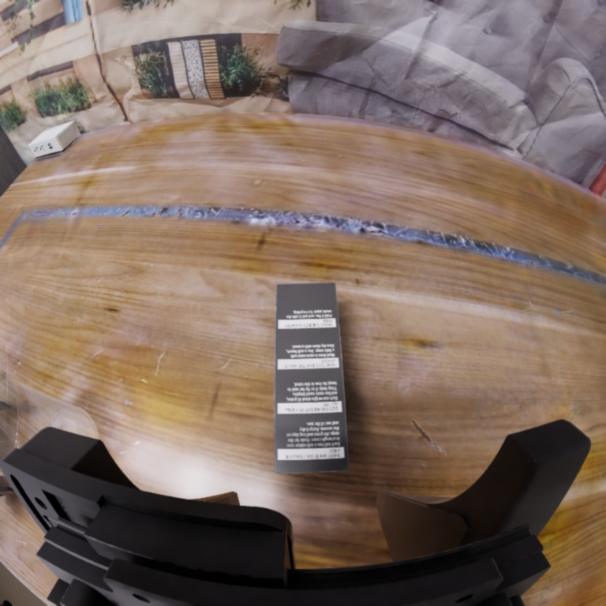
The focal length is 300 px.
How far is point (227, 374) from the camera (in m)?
0.224
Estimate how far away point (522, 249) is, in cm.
28.6
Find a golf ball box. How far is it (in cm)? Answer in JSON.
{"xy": [323, 448], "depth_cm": 15.9}
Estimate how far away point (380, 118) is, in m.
0.424
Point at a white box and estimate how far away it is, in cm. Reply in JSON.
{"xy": [65, 136], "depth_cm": 44.8}
